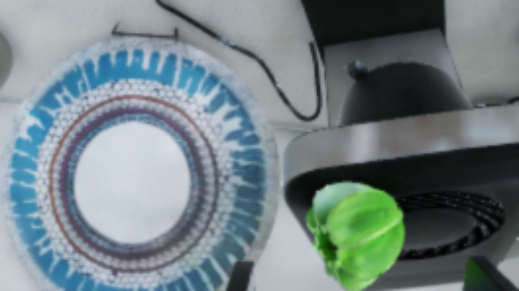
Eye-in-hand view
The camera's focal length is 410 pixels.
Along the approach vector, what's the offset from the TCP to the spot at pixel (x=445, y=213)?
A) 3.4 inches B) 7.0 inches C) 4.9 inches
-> A
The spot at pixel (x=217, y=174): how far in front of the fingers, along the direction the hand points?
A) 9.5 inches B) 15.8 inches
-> B
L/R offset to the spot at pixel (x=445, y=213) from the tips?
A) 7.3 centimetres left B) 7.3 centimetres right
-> B
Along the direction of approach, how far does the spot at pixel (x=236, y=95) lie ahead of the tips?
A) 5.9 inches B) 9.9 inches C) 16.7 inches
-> C
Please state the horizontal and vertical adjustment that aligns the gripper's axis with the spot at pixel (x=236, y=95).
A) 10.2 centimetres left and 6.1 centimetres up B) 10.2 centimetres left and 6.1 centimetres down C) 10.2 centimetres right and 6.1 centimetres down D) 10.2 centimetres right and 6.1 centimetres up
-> A
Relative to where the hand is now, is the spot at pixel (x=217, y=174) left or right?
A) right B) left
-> B
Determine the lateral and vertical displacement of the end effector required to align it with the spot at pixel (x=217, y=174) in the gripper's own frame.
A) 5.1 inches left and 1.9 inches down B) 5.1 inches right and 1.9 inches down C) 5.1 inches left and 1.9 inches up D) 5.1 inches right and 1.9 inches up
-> A
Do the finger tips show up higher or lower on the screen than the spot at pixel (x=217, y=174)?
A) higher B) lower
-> B
